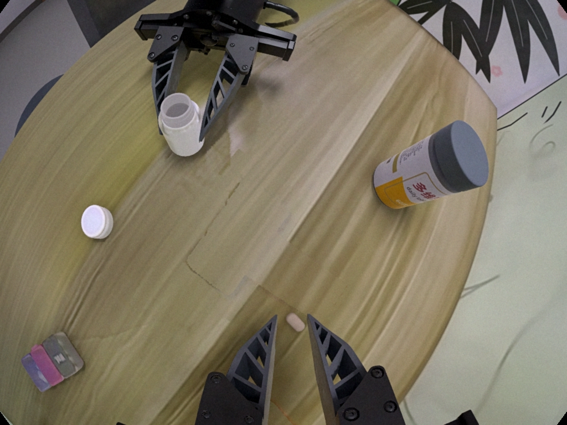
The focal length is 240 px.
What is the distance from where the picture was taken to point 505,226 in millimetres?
228

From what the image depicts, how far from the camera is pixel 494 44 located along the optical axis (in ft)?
0.802

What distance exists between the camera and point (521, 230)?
0.197 m

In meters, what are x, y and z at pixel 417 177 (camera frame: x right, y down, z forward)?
(0.105, -0.028, 0.166)

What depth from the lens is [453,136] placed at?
127 millimetres

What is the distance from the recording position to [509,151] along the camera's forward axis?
27.7 cm

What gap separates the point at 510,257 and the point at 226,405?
32.9 centimetres

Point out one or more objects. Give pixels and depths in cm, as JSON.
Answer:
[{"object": "small white bottle", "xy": [186, 122], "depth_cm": 14.9}, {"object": "grey screw cap", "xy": [454, 156], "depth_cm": 12.7}]

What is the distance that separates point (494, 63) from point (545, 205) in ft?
1.072

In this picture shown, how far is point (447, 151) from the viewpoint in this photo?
131mm

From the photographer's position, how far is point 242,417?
6.0cm

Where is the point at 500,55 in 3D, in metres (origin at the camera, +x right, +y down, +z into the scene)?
(0.425, -0.309, 0.253)

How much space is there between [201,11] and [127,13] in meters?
0.244

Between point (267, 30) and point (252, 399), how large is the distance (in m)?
0.239

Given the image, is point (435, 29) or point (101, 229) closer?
point (101, 229)

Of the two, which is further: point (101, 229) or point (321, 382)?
point (101, 229)

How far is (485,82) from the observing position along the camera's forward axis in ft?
1.091

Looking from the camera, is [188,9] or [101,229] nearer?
[188,9]
